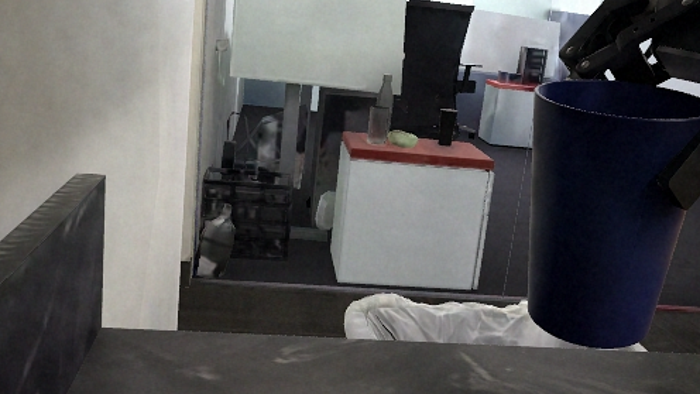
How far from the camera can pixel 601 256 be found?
0.325m

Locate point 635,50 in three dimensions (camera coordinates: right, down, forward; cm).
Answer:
(14.5, -7.5, 36.1)

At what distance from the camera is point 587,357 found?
1.589 ft

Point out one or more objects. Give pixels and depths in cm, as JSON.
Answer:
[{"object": "dark blue cup", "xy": [597, 129], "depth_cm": 30.4}]

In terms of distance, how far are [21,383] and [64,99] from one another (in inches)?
6.20

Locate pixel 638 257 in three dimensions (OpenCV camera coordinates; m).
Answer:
(0.131, 0.028, 0.324)

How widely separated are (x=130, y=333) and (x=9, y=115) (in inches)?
7.32

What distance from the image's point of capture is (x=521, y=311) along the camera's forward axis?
3.121 feet

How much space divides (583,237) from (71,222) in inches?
9.70

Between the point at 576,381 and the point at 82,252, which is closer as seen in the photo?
the point at 82,252

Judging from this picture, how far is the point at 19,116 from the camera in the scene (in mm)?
323

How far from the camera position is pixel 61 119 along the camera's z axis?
390mm

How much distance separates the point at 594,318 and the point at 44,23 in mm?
296

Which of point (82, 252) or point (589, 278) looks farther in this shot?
point (82, 252)

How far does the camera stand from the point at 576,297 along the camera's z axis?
33.9 cm

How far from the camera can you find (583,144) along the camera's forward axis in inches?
12.21

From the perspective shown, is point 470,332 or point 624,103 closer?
point 624,103

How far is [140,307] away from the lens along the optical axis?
723mm
